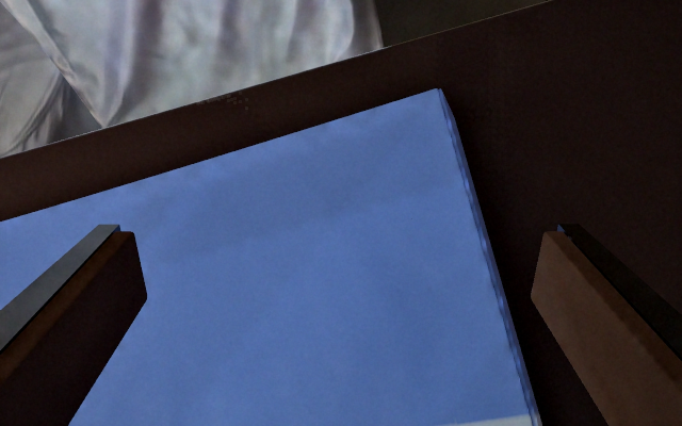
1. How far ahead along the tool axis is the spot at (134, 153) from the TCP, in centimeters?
12.1 cm.
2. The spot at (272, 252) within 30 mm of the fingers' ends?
No.
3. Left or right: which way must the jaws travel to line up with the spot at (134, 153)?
Left.
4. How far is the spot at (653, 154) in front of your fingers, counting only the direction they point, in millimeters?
71 mm.
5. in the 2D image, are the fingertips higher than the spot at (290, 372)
Yes.
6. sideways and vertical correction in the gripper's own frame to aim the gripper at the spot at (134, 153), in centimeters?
Left: 9.0 cm / down: 1.8 cm.
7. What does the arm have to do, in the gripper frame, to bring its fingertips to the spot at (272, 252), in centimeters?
Left: 2.2 cm / down: 3.0 cm / forward: 5.6 cm.
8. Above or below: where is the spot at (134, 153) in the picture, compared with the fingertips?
Above.
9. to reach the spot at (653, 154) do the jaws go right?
Yes.
